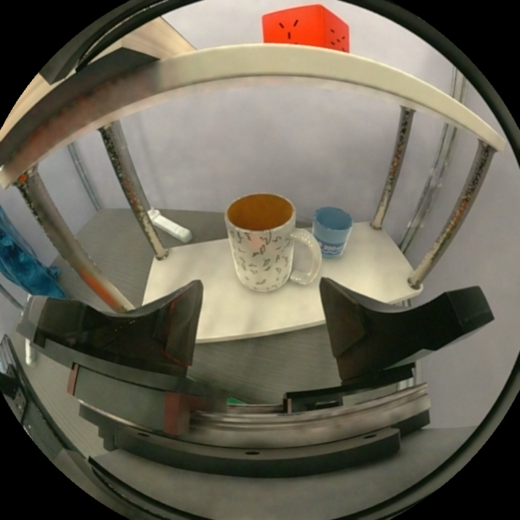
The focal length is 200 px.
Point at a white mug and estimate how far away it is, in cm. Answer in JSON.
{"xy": [262, 232], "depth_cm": 21.3}
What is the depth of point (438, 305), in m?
0.04
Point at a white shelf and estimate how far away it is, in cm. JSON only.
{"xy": [380, 278], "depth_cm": 30.3}
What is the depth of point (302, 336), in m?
0.32
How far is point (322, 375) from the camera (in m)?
0.27
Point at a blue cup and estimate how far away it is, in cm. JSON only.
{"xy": [334, 223], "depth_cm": 34.8}
